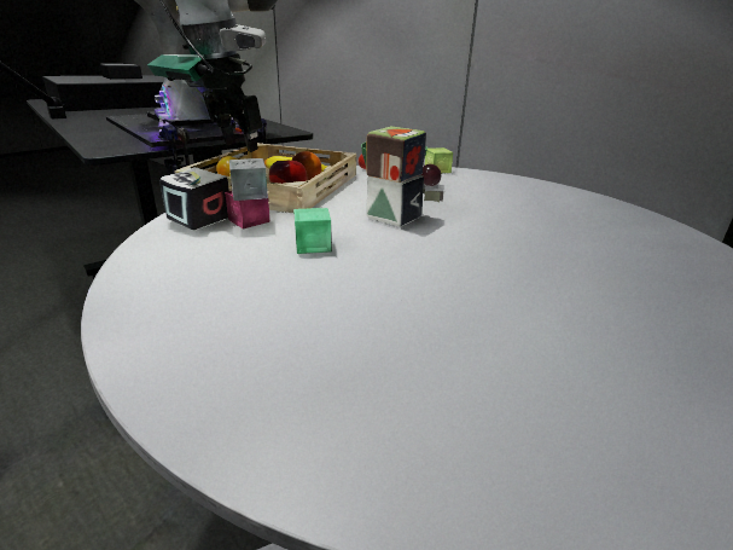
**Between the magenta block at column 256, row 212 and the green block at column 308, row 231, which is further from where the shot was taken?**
The magenta block

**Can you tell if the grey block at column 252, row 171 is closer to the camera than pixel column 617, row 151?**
Yes

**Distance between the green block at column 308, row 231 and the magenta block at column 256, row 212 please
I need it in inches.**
Roughly 5.8 inches

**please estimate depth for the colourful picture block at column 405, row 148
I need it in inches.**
Roughly 26.2 inches

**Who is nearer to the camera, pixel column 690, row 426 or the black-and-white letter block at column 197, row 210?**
Pixel column 690, row 426

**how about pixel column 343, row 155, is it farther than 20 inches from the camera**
Yes

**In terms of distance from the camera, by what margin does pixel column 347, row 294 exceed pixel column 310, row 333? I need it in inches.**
Roughly 2.8 inches

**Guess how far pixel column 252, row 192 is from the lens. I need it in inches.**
Roughly 26.8 inches

